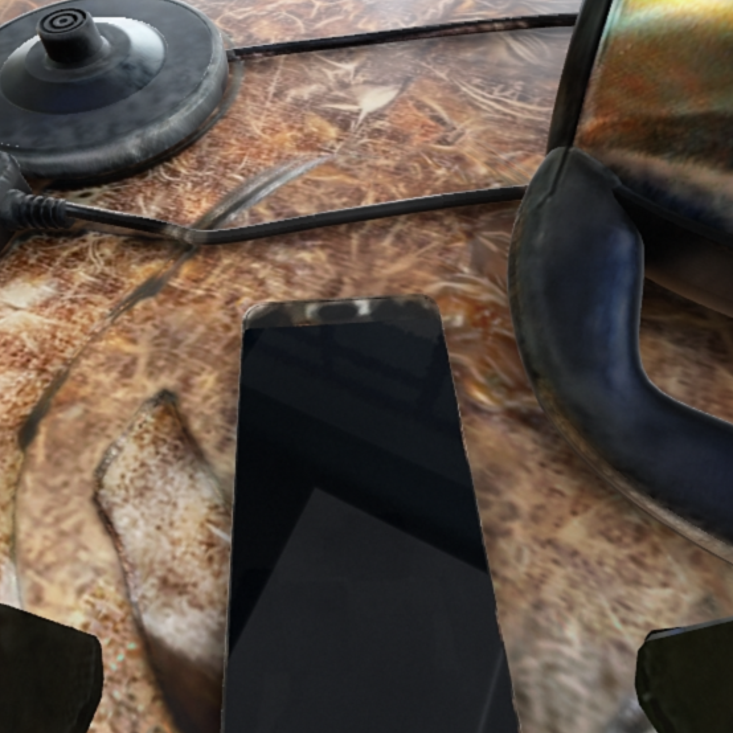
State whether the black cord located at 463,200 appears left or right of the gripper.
right
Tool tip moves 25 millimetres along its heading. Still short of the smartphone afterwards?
yes
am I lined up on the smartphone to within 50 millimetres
yes
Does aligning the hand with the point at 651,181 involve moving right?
yes
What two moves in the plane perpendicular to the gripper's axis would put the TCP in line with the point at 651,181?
80 millimetres to the right, 80 millimetres up
